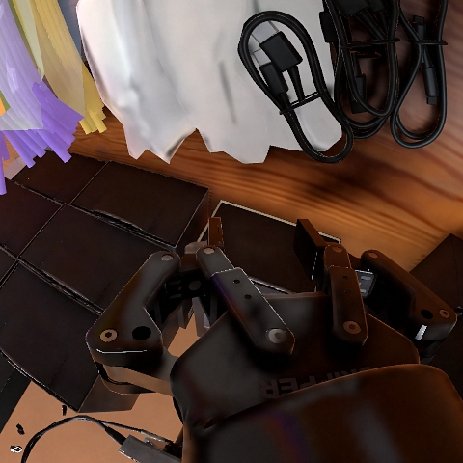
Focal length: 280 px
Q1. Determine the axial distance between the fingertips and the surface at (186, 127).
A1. about 0.8 centimetres

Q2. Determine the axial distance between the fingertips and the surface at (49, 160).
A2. about 10.2 centimetres

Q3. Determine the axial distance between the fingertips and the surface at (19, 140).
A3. about 2.0 centimetres

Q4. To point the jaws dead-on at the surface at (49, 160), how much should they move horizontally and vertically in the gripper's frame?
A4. 19.6 centimetres left, 2.9 centimetres up

